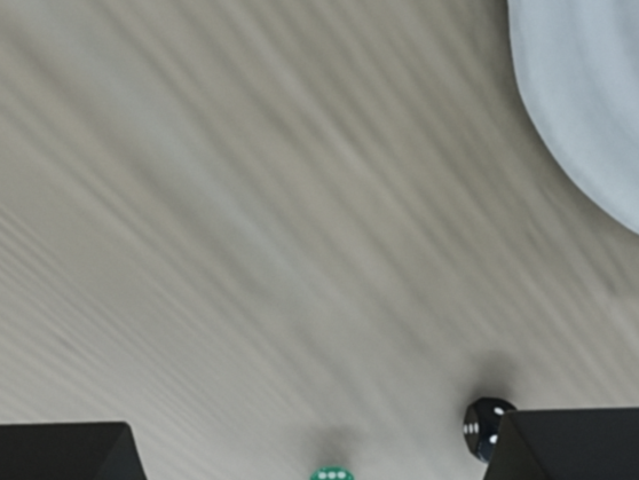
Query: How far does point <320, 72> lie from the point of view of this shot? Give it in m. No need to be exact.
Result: 0.11 m
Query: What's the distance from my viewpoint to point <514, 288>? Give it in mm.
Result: 132 mm
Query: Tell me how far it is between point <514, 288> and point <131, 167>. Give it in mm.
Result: 107 mm
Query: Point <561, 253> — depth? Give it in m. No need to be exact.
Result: 0.13 m
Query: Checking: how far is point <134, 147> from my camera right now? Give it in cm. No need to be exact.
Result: 12 cm
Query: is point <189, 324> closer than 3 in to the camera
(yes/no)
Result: No
